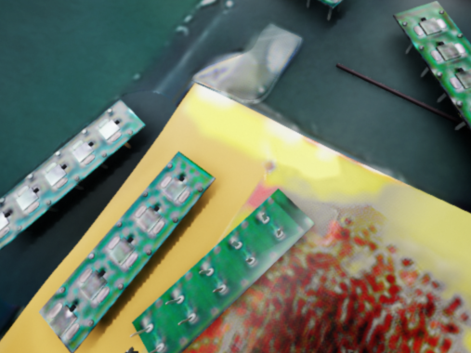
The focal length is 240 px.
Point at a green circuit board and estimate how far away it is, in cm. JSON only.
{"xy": [158, 324], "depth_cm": 17.8}
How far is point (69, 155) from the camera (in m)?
0.213
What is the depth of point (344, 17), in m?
0.257
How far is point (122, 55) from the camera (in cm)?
27.7
